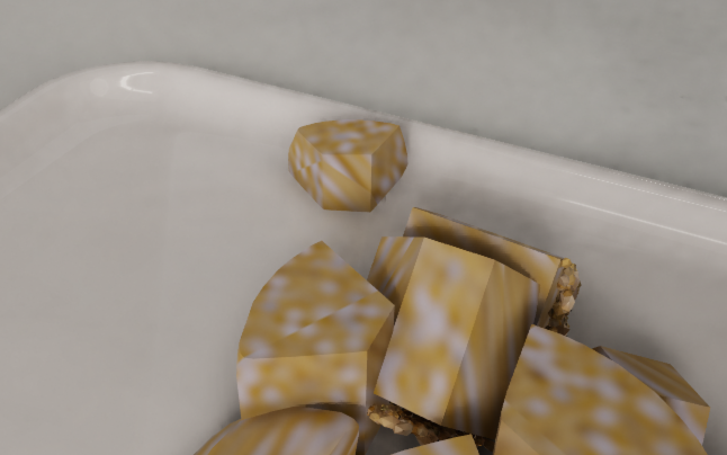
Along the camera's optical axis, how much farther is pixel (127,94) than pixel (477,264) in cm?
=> 8.6 cm
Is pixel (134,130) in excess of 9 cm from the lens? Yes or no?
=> yes
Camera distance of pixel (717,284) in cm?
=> 18.2 cm
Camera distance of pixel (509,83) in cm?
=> 25.5 cm
